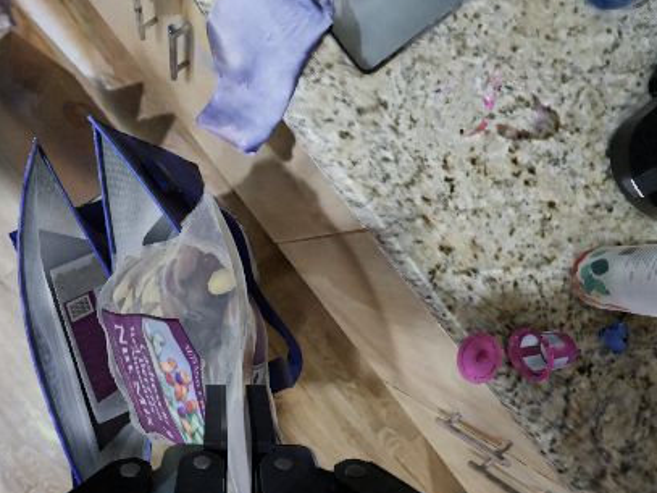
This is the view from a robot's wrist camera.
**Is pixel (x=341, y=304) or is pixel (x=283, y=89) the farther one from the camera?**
Pixel (x=341, y=304).

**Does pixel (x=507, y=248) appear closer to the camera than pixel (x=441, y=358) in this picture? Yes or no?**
Yes.

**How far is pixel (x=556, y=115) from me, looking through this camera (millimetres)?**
About 659 mm.

